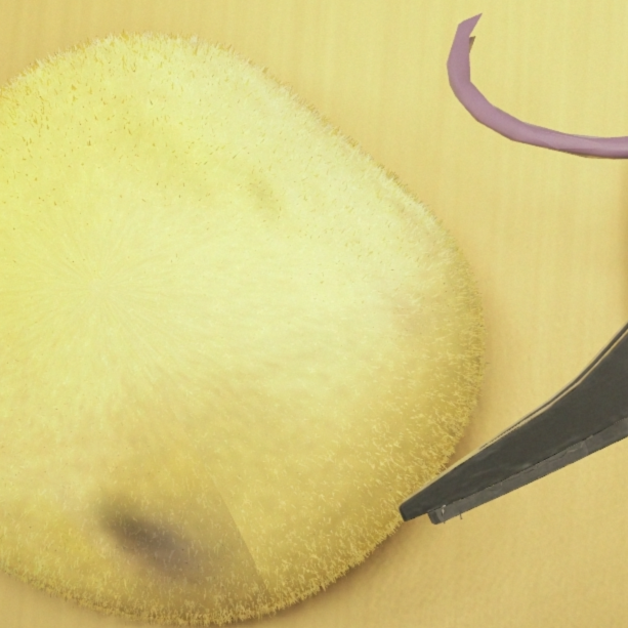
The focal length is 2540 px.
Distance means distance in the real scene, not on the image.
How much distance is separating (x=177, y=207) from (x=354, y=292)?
6.1cm

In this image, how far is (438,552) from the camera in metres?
0.872

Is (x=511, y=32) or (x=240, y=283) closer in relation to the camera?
(x=240, y=283)

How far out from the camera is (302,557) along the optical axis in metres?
0.805

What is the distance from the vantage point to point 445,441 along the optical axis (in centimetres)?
82.1

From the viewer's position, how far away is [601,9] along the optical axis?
0.901 metres

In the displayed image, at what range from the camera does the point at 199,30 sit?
35.43 inches

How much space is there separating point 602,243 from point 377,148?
0.086 meters

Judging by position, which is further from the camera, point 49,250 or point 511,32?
point 511,32

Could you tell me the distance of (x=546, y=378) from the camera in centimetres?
88.1

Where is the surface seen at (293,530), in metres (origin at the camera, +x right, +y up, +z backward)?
(-0.006, -0.068, -0.793)

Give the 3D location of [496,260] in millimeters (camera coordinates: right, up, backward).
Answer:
(64, 19, -887)

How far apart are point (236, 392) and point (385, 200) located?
0.288 ft

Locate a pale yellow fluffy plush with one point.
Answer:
(128, 418)

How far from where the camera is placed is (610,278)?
88.6cm

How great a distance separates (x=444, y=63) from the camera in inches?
35.35

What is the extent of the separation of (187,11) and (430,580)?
21.8 centimetres
